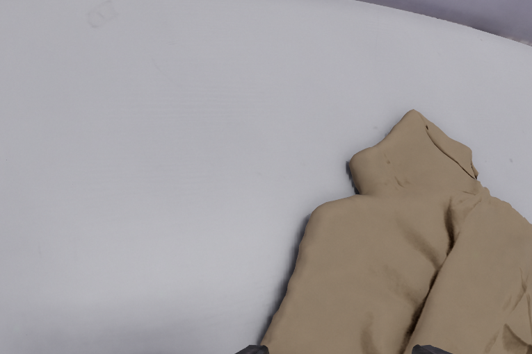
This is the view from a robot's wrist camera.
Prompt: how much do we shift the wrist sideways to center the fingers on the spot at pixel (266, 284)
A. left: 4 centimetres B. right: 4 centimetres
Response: A.

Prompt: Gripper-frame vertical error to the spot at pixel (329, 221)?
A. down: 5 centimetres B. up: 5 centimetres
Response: A.

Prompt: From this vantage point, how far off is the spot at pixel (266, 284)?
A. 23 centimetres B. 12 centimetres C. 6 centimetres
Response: A.

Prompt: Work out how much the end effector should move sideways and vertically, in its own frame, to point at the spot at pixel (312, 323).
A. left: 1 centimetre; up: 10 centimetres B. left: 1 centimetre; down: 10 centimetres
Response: B.

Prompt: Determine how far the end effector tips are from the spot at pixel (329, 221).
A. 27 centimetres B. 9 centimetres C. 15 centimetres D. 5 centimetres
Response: C.

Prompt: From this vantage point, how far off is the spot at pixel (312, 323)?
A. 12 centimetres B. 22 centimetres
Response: B.

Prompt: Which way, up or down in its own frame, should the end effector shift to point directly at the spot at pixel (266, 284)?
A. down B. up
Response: A.

